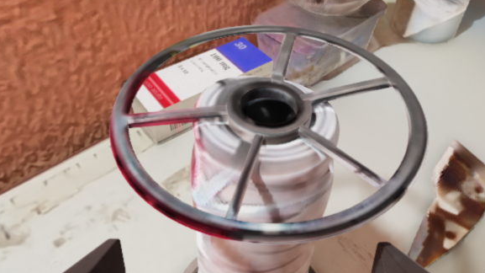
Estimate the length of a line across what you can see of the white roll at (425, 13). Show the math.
Actual size ≈ 6.4 cm
Endpoints: (395, 3), (458, 24)
Size in the image = √((458 − 395)² + (24 − 3)²) = 66 px
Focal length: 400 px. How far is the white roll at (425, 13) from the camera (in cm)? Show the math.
Distance = focal length × actual size / size in the image = 400 × 6.4 / 66 = 38.8 cm
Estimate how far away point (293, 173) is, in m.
0.11
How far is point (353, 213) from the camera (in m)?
0.09
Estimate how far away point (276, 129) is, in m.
0.11
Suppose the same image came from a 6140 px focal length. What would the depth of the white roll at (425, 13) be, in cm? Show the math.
Distance = focal length × actual size / size in the image = 6140 × 6.4 / 66 = 595.4 cm
